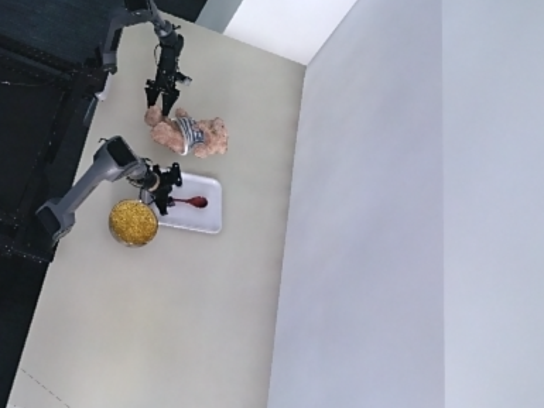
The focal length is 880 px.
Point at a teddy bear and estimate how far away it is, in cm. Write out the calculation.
Pixel: (199, 139)
Endpoints: (144, 121), (227, 143)
Apparent span = √((227 - 144)² + (143 - 121)²) = 86 px
True span ≈ 28.1 cm
Distance = focal length · true span / apparent span = 880 · 28.1 / 86 = 287.5 cm
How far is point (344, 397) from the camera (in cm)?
204.4
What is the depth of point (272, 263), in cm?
275.1
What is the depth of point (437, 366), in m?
1.71
